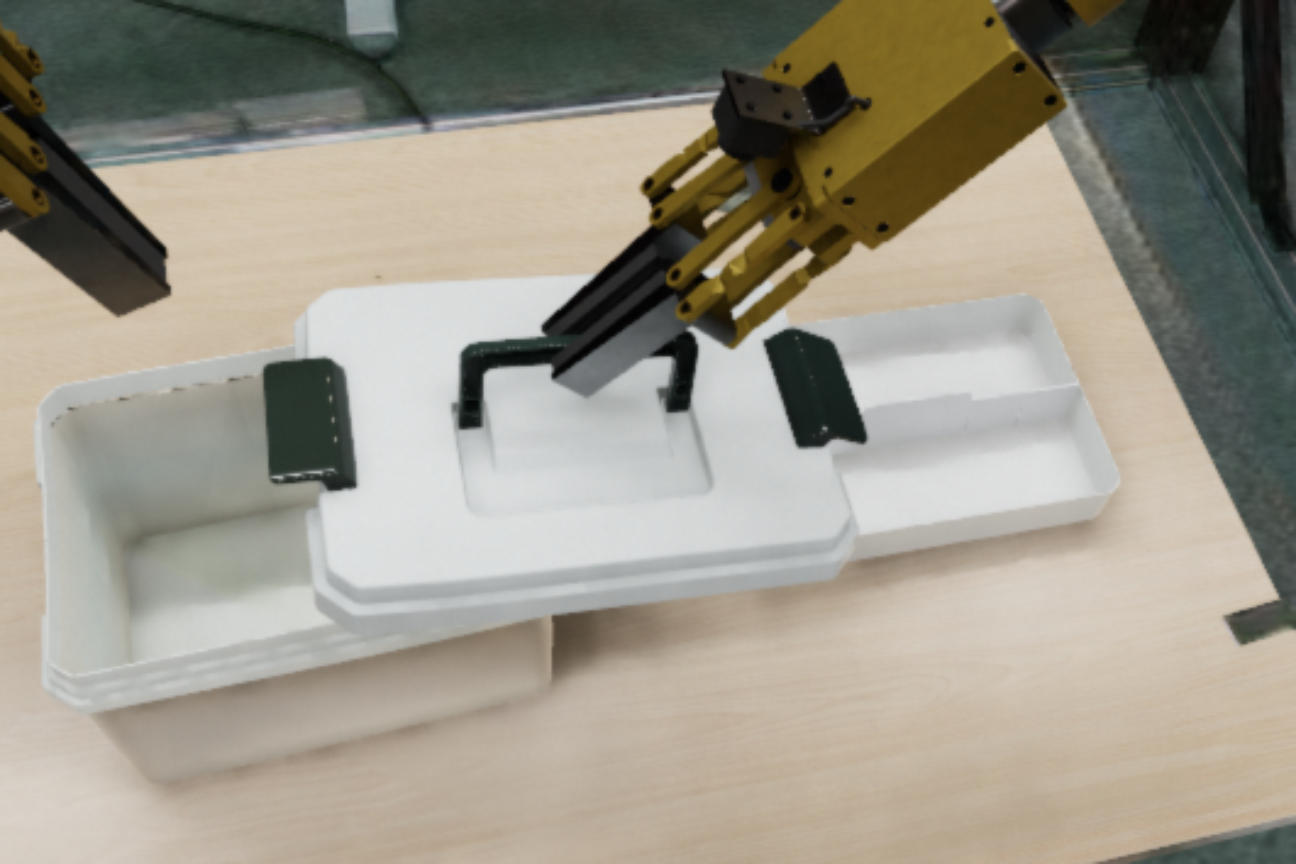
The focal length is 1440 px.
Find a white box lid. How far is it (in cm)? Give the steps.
Pixel: (416, 433)
Endpoints: (269, 468), (863, 420)
Size in the image = sqrt((863 - 269)^2 + (468 - 420)^2) = 596 px
Actual size: about 26.4 cm
Depth = focal length * actual size / size in the image = 1440 * 26.4 / 596 = 63.8 cm
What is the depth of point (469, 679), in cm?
74.1
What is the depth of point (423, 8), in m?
2.037
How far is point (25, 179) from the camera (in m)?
0.432
